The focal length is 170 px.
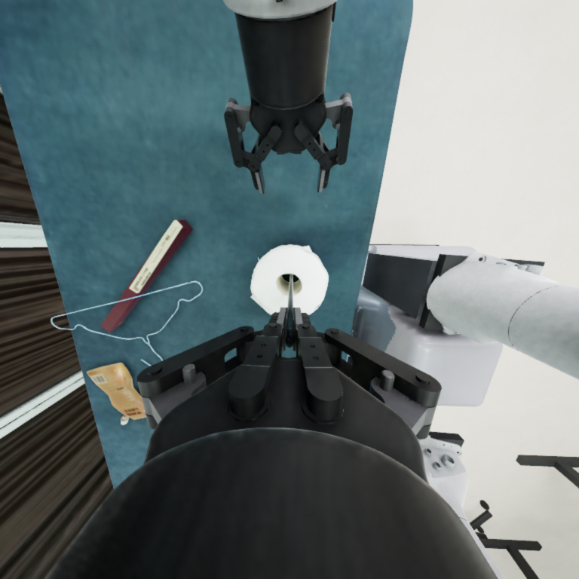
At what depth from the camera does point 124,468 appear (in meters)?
0.58

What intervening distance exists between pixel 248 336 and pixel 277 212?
317 millimetres

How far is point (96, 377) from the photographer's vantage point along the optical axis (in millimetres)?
463

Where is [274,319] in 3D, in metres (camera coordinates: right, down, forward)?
(-0.012, 0.024, 0.140)

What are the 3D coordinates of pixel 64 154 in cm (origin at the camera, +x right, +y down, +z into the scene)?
(-45.0, -27.1, 34.3)

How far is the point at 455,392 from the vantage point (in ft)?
1.40

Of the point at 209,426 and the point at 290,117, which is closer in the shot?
the point at 209,426

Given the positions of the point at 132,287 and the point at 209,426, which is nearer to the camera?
the point at 209,426

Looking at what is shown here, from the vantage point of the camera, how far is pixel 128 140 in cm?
33.4

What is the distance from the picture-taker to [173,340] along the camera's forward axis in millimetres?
445

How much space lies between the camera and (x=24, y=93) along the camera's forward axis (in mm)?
320

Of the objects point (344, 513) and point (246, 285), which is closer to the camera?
point (344, 513)

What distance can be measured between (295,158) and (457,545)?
424 millimetres

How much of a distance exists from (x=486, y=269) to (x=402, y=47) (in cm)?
40.7

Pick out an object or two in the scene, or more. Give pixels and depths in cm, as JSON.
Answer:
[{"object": "dark red long box", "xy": [177, 230], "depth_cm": 34.4}, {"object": "orange spout pouch", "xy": [114, 377], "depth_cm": 45.8}]

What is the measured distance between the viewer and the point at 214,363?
0.293 ft

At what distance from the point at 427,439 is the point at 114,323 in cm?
87.3

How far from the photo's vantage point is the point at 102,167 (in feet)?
1.14
